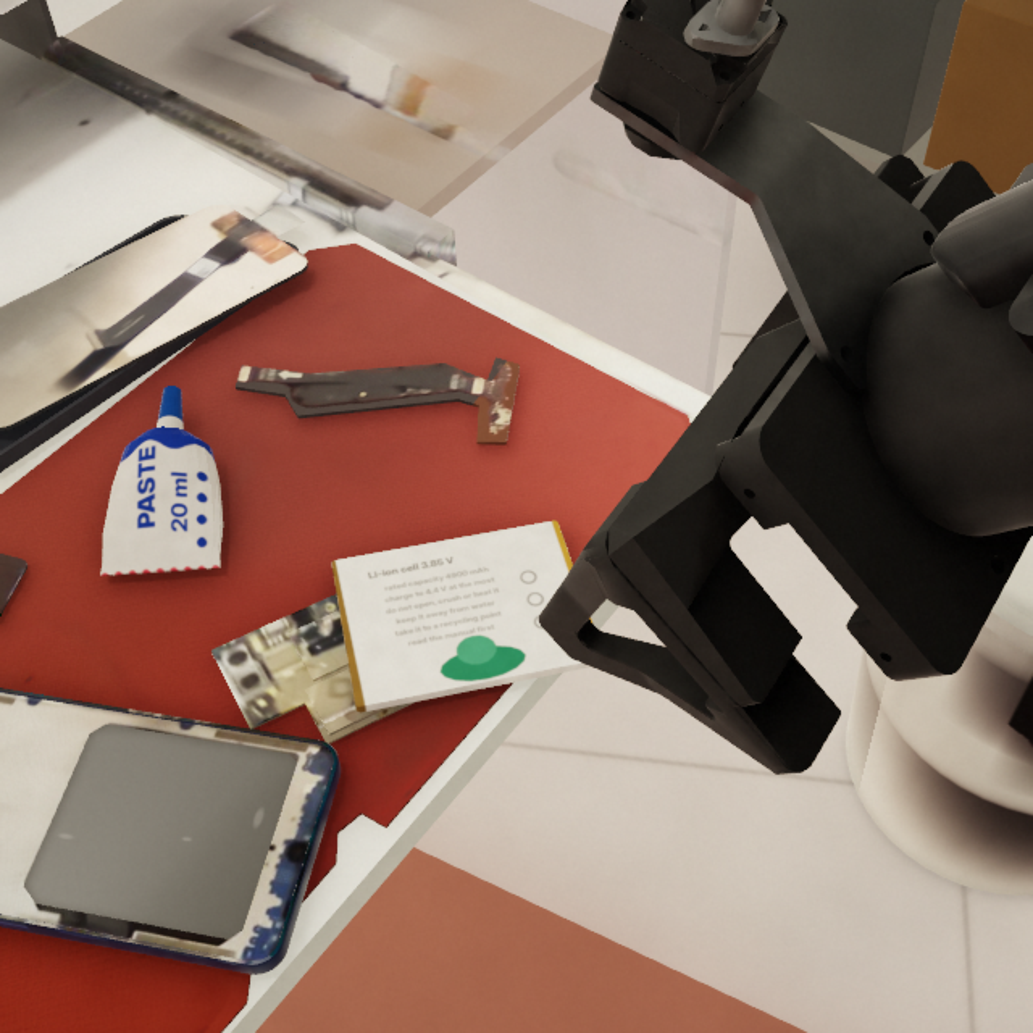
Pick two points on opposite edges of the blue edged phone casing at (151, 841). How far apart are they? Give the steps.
True size ≈ 7.9 cm
Edge pixels: (134, 951), (172, 717)
Apparent size = √((172 - 134)² + (951 - 717)²) = 237 px
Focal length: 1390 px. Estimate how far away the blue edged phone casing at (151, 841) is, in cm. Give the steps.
Distance = focal length × true size / apparent size = 1390 × 7.9 / 237 = 46.3 cm
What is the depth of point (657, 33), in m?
0.25
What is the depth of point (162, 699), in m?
0.48
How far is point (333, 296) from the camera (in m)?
0.60
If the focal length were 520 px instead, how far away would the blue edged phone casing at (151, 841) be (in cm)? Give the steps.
Distance = focal length × true size / apparent size = 520 × 7.9 / 237 = 17.3 cm
